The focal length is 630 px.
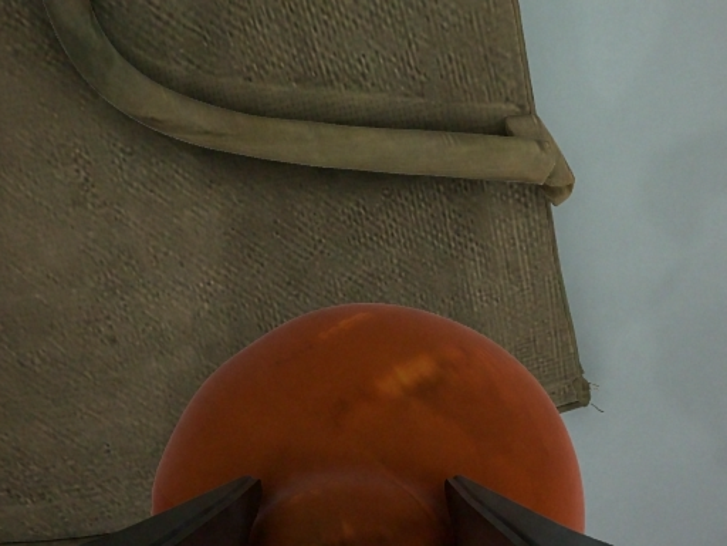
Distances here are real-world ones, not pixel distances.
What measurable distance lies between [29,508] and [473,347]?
187 millimetres

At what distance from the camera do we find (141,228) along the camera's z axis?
21.9 centimetres

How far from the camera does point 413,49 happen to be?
0.201m

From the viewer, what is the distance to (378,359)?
109 millimetres

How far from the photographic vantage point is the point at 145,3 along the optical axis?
20.9 centimetres

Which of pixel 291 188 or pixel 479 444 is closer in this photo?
pixel 479 444

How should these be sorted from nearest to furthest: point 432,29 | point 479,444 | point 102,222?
point 479,444, point 432,29, point 102,222

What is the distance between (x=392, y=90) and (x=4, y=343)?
0.521 feet

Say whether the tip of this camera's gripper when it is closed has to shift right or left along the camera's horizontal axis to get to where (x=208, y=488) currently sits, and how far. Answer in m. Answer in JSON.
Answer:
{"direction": "left", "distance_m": 0.022}

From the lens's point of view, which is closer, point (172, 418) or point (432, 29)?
point (432, 29)

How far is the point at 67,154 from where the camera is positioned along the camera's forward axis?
0.217 m

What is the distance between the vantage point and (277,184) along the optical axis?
0.710ft

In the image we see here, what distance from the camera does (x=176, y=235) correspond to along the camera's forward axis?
0.220 m

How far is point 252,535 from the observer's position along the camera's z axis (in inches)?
3.23

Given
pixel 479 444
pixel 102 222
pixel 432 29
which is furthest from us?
pixel 102 222

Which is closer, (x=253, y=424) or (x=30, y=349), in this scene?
(x=253, y=424)

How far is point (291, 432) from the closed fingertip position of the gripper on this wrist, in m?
0.013

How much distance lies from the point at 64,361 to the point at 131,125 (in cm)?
8.5

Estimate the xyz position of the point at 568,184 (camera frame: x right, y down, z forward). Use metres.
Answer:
(0.065, -0.028, 0.200)

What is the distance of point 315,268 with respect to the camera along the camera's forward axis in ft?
0.725

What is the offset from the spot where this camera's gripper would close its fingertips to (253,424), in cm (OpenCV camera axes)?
(-1.5, -0.9, 0.8)

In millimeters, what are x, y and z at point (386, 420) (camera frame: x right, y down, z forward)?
(4, 23, 100)

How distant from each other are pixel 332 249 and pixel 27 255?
106mm

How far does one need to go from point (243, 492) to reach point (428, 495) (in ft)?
0.086

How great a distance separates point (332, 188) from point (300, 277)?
33mm

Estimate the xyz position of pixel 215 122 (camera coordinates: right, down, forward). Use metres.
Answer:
(-0.047, -0.047, 0.201)

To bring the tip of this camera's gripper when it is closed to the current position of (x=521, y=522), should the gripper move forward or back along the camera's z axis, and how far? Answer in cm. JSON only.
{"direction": "back", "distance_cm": 3.5}
